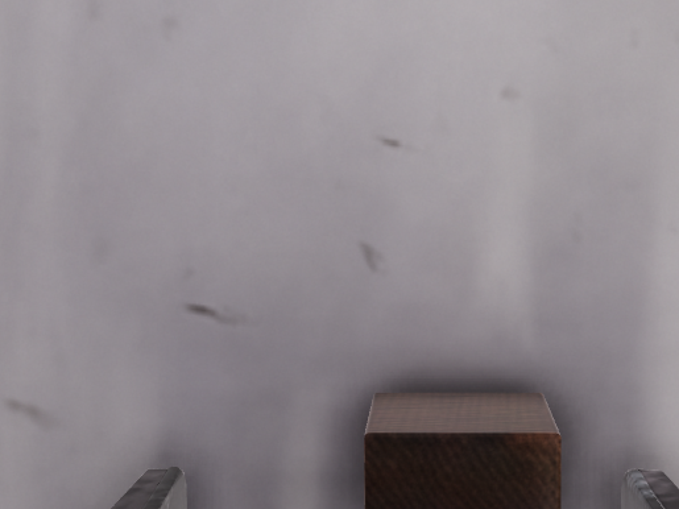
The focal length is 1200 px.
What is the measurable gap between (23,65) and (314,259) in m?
0.06

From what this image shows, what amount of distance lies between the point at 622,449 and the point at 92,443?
0.09 m

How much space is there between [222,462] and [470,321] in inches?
2.00

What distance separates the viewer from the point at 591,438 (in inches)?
8.25

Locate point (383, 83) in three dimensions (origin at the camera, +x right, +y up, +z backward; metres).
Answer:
(0.007, 0.029, -0.207)

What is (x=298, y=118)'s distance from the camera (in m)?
0.21

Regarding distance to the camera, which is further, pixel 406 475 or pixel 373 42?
pixel 373 42

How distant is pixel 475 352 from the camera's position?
21.0 cm

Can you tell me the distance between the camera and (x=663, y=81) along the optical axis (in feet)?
0.66

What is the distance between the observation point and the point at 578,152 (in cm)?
20.5

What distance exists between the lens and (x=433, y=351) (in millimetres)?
210

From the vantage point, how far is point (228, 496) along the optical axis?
216mm

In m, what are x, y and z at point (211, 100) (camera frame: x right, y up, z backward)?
(-0.022, 0.027, -0.209)

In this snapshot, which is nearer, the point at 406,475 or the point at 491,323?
the point at 406,475

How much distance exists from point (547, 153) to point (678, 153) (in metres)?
0.02

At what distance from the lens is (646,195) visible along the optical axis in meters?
0.20

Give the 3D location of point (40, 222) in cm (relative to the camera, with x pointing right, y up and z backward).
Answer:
(-5.3, 0.6, -21.4)

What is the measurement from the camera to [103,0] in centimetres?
20.9

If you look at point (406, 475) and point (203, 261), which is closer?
point (406, 475)

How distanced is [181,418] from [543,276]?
69 mm

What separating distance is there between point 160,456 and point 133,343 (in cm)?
2.1
